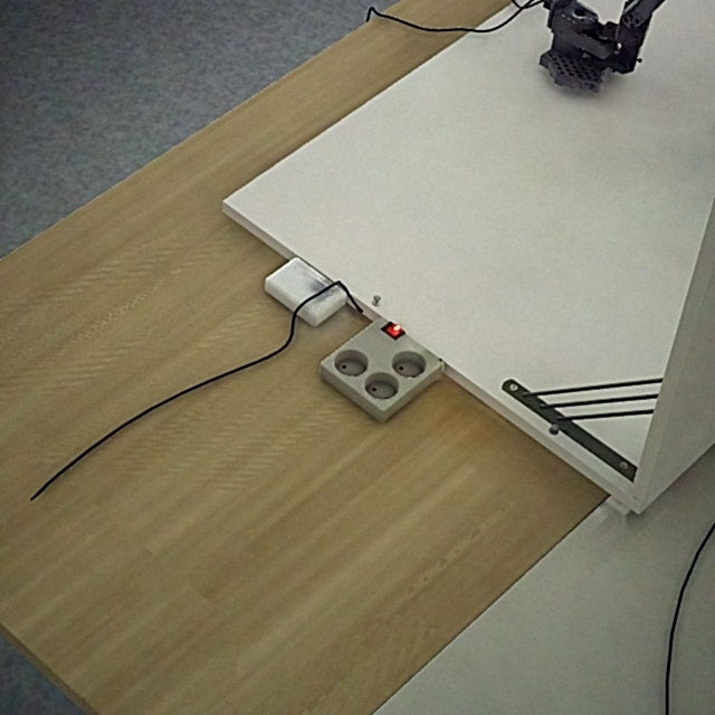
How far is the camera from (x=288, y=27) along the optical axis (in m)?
3.659

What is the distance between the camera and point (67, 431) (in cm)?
205.9

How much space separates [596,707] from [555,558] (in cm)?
17.7

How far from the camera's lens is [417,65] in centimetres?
248.2

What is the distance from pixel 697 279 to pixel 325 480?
0.477 metres

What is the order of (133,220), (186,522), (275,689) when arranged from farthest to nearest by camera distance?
(133,220) > (186,522) > (275,689)

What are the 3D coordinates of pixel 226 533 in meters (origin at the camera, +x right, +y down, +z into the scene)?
(-0.134, 0.180, 1.986)

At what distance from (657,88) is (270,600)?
0.907 m

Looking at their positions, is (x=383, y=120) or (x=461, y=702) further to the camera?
(x=383, y=120)

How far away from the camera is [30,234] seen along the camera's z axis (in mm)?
3265

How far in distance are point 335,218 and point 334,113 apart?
202 millimetres

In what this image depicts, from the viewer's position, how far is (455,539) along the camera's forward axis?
6.562 feet

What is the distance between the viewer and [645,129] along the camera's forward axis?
94.62 inches

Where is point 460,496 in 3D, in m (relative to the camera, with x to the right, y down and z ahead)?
(0.108, 0.146, 2.036)

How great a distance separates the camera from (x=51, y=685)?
2.703 metres

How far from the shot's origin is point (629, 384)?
1.963 meters

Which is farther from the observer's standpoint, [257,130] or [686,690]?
[257,130]
